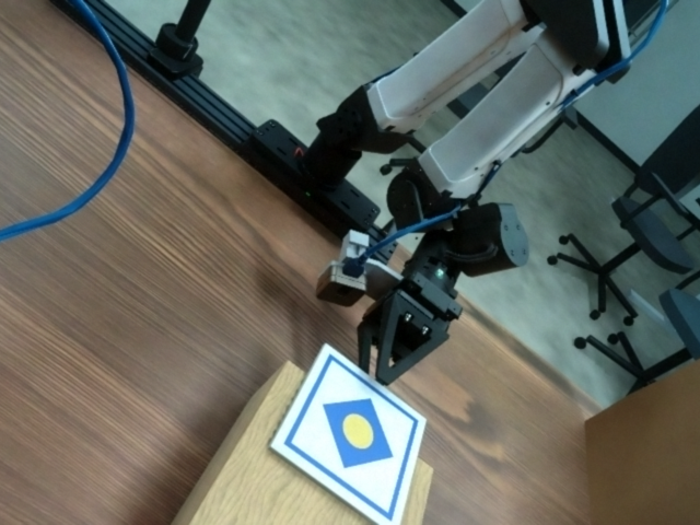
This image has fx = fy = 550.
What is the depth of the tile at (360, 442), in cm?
46.4
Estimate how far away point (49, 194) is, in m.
0.519
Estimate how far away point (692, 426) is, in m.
0.647
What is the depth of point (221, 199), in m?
0.655
